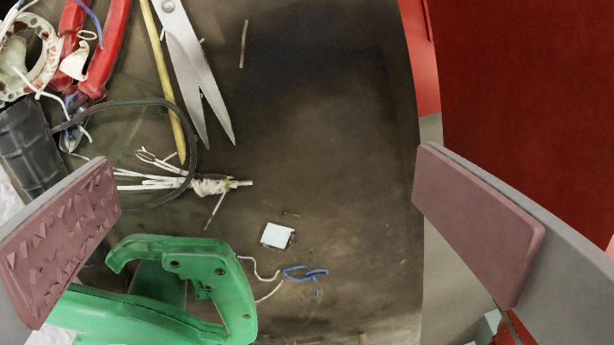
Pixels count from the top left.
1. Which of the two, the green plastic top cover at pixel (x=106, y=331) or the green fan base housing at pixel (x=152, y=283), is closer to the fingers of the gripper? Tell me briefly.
The green plastic top cover.
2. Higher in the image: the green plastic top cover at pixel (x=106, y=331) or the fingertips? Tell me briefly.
The fingertips are higher in the image.
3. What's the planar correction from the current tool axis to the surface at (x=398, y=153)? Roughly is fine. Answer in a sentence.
Go 0.14 metres to the right and 0.06 metres down.
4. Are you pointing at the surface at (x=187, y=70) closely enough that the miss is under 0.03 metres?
no
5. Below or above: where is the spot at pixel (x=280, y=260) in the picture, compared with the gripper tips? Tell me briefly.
In the picture, the spot at pixel (x=280, y=260) is below the gripper tips.
